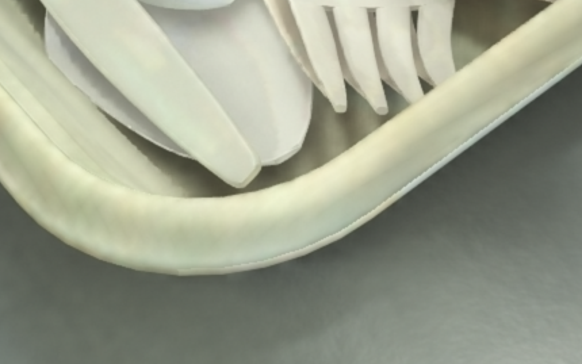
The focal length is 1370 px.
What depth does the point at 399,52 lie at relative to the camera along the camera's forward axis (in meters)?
0.192

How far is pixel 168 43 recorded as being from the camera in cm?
19.0

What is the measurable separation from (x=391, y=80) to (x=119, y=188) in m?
0.064

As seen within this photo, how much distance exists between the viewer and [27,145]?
141 mm

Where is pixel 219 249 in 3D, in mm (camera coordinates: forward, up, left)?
(133, -7, 7)

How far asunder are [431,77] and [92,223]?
0.066 metres

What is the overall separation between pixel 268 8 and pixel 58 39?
0.105 ft

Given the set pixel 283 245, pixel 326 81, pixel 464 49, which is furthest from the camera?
pixel 464 49

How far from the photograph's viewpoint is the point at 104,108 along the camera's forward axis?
195 millimetres

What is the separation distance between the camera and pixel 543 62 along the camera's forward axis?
14.1 centimetres

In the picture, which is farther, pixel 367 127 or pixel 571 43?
pixel 367 127

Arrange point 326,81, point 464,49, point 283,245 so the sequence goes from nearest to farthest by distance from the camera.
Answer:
1. point 283,245
2. point 326,81
3. point 464,49

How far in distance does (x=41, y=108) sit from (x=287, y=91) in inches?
2.02

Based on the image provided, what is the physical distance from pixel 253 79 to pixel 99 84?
2.3 centimetres

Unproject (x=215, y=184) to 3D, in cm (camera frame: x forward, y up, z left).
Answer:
(19.6, 0.0, 1.1)

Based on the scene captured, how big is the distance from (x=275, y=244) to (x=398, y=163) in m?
0.015

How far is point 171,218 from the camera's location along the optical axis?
0.134 meters

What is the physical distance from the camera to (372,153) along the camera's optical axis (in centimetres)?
13.6

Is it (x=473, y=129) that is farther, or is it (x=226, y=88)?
(x=226, y=88)

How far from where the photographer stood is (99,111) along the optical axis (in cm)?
19.5

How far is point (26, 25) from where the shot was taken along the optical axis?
0.212 m

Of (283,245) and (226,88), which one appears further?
(226,88)

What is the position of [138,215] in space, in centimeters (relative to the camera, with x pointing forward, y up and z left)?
(13.5, -0.3, 1.5)
